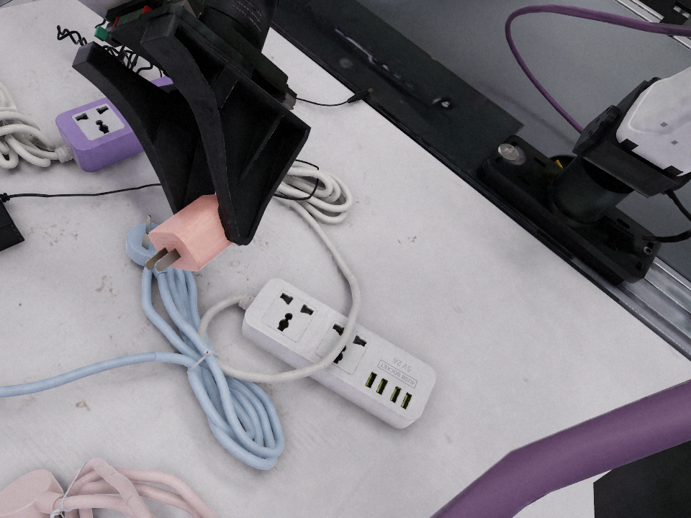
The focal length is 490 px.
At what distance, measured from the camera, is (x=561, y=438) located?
0.071 metres

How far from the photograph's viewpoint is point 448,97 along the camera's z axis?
0.611 metres

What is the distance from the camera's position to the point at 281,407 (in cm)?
38.8

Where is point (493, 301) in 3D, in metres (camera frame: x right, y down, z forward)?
(0.145, 0.042, 0.482)

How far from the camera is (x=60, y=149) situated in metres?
0.438

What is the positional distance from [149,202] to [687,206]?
0.625m

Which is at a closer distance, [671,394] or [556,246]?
[671,394]

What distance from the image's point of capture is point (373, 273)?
1.533 ft

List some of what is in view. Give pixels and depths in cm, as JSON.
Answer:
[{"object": "white power strip", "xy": [371, 383], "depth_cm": 39.1}, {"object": "pink plug adapter", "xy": [184, 245], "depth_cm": 27.0}, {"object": "light blue power cable", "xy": [80, 374], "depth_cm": 31.7}]

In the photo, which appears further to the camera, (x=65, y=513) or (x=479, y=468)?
(x=479, y=468)

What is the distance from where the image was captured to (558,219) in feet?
1.701

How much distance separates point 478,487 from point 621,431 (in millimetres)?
21

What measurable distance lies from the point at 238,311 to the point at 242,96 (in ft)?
0.670

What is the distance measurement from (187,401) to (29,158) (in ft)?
0.828

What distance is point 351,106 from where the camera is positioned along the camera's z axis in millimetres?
570

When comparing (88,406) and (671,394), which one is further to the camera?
(88,406)

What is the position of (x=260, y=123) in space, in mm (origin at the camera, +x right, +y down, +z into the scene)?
(-49, -79, 283)

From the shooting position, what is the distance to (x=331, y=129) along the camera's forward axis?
0.545m
